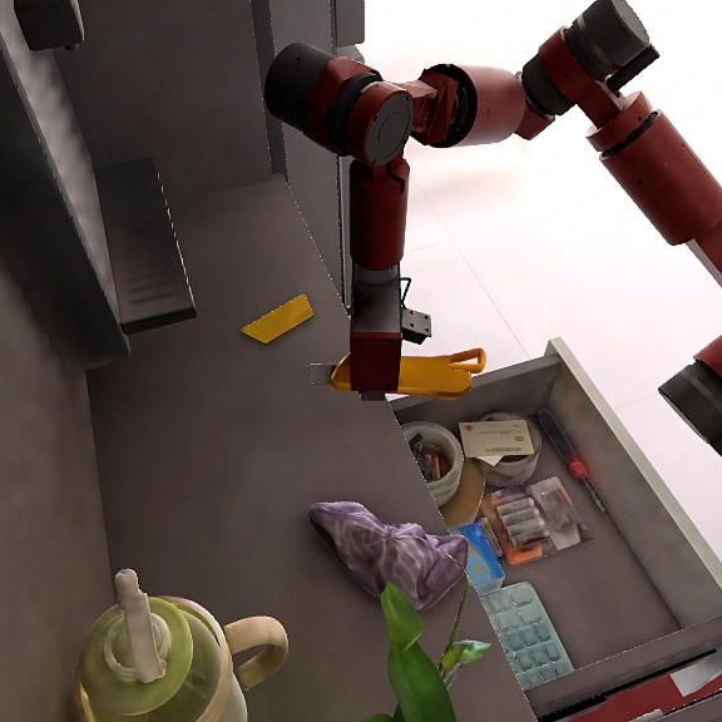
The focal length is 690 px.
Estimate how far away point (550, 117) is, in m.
0.728
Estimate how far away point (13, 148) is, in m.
0.550
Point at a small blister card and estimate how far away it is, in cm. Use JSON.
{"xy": [549, 491], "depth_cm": 86.9}
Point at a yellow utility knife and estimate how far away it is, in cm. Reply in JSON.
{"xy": [439, 370], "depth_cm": 71.3}
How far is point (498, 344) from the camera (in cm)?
213.3
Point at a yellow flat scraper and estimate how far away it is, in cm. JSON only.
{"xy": [297, 306], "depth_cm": 91.6}
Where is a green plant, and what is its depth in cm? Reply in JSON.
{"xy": [413, 692], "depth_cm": 42.0}
